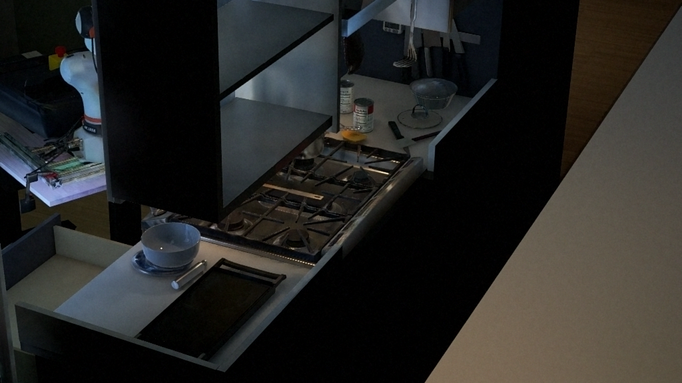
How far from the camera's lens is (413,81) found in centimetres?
483.0

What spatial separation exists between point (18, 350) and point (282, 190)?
1045 mm

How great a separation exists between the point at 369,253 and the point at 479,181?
3.511 feet

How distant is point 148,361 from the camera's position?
3189 mm

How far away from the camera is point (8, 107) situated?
448.5cm

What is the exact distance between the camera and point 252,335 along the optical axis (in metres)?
3.232

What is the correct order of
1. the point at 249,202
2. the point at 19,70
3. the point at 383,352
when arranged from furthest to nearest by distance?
the point at 19,70 → the point at 383,352 → the point at 249,202

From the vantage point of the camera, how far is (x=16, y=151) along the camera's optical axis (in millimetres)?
4307

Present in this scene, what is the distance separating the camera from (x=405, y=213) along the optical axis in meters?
4.201

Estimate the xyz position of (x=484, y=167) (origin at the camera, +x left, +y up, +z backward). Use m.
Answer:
(-0.573, 0.094, -4.910)

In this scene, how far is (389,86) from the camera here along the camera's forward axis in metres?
4.970

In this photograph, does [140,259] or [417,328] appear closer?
[140,259]

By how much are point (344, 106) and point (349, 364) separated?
3.718 ft

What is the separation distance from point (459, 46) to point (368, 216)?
1178mm

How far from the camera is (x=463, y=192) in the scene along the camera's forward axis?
471.6cm

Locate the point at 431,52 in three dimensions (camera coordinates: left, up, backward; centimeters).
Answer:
(-36.1, 55.4, -487.7)

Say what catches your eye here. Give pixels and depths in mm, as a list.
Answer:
- black tray (206, 320): 3428 mm
- bowl (172, 241): 3748 mm

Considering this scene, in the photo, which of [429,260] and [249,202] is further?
[429,260]
